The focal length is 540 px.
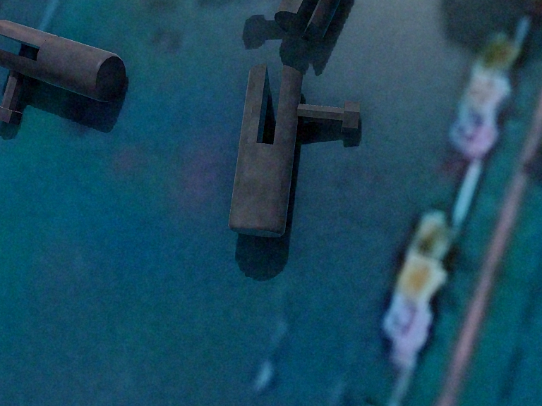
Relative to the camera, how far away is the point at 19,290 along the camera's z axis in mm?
244

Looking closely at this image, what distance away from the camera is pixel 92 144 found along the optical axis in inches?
9.87

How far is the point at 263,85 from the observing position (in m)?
0.212

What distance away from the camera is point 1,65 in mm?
258

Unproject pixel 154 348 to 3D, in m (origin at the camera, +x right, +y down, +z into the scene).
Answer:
(-0.048, 0.060, 0.222)

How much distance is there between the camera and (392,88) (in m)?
0.221

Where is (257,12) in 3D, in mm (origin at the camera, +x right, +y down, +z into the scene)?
(-6, -86, 244)

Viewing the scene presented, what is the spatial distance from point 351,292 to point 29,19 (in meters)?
0.211

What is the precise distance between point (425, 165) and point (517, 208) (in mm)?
37

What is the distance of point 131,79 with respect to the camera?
0.253 m

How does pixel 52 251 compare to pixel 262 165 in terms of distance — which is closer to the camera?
pixel 262 165

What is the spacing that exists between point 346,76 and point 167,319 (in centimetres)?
12.5

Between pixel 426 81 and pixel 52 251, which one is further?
pixel 52 251

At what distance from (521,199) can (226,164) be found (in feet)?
0.383

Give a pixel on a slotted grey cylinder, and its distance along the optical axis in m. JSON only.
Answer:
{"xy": [265, 206], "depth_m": 0.203}

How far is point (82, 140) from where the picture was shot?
0.253m

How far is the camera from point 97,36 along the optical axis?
10.36 inches

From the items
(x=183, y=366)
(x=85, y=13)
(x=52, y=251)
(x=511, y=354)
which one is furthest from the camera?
(x=85, y=13)
